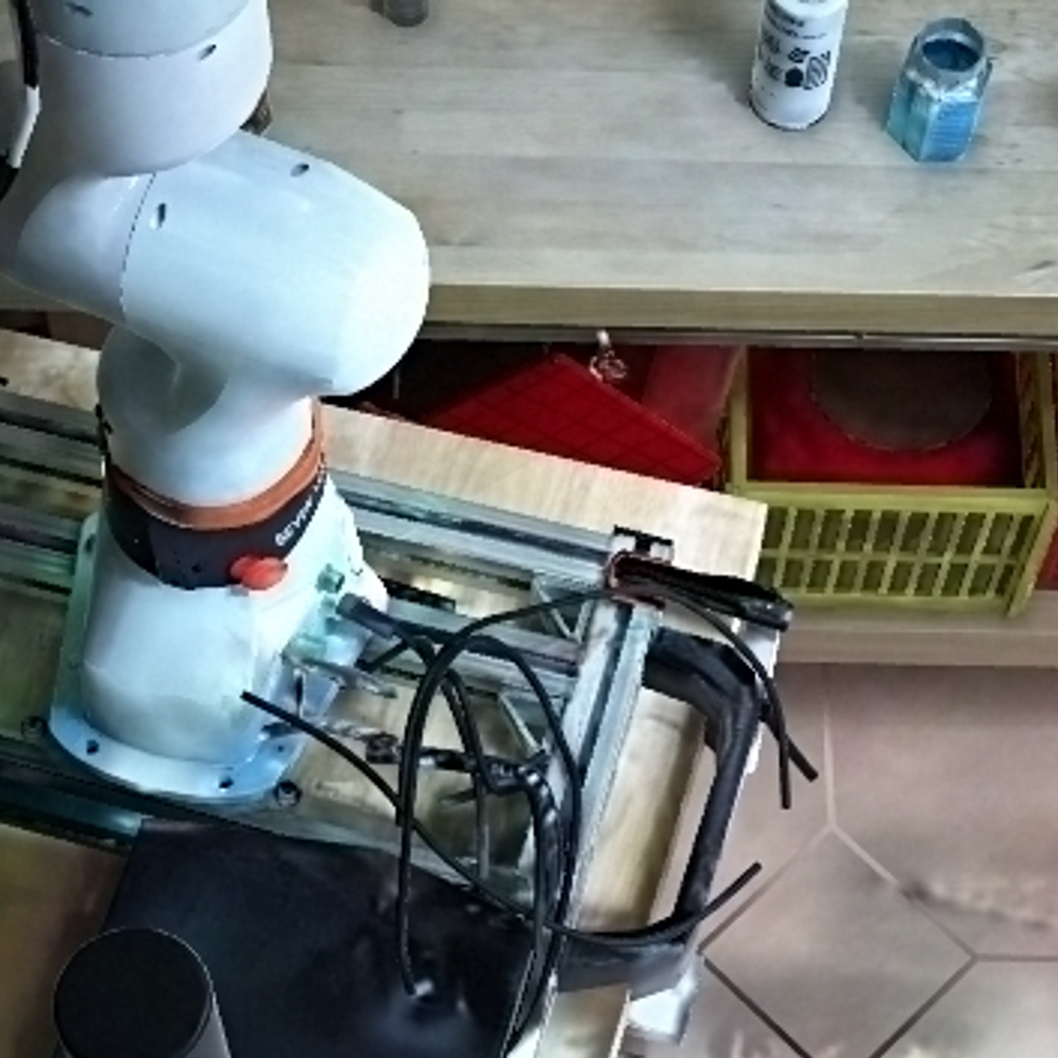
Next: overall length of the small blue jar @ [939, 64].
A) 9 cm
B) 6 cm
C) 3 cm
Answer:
A
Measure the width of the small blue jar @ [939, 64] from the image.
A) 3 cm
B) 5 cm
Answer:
B
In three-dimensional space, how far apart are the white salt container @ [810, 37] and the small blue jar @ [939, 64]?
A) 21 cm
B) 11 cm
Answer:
B
